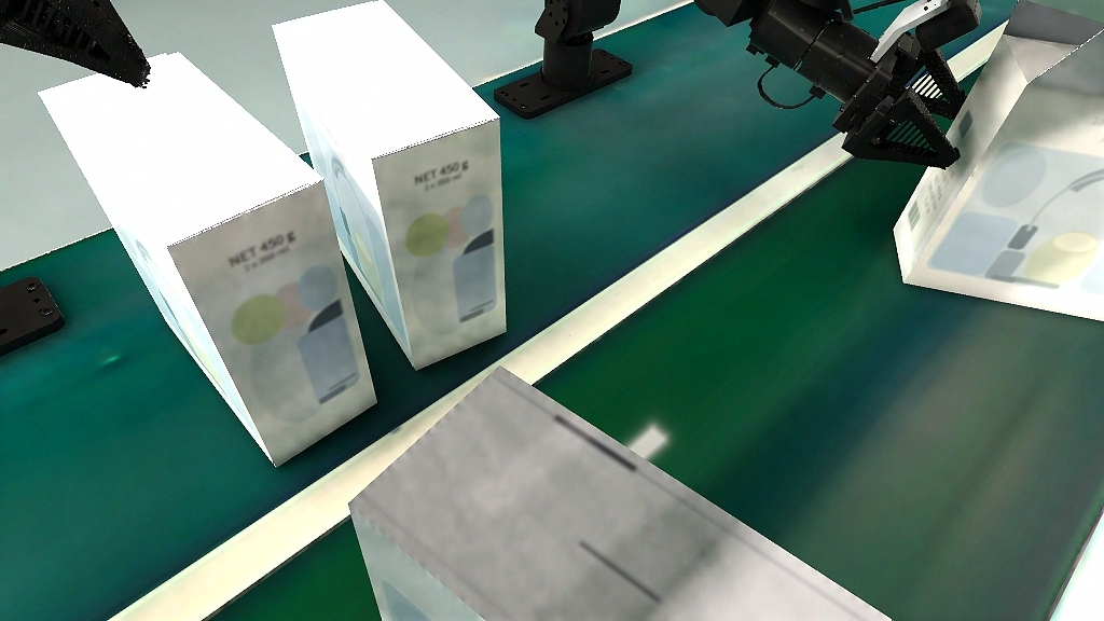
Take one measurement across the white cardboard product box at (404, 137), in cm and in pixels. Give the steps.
Actual size: about 27.9 cm
Edge pixels: (365, 3), (467, 348)
Size in pixels = sqrt((467 - 365)^2 + (348 - 3)^2) = 360 px
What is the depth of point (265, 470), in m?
0.484
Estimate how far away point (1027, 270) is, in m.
0.623
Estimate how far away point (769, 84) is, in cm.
92.4
